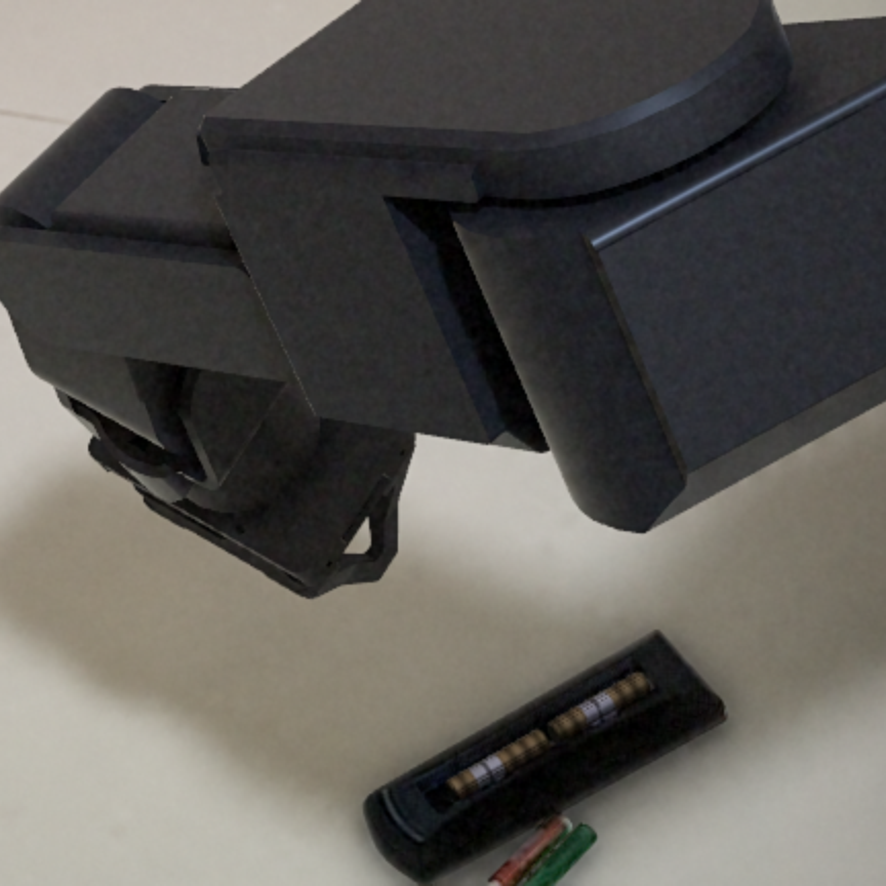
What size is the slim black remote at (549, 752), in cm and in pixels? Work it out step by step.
Actual size: about 16.2 cm
Edges: (377, 849), (697, 671)
Size in pixels = sqrt((697 - 377)^2 + (849 - 671)^2) = 366 px
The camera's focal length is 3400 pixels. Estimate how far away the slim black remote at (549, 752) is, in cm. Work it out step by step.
Distance from the camera = focal length * actual size / size in pixels = 3400 * 16.2 / 366 = 150.5 cm
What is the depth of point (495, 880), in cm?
143.1
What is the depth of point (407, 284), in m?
0.857
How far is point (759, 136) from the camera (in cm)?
78.7
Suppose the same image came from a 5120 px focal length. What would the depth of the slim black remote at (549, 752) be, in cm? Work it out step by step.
Distance from the camera = focal length * actual size / size in pixels = 5120 * 16.2 / 366 = 226.6 cm
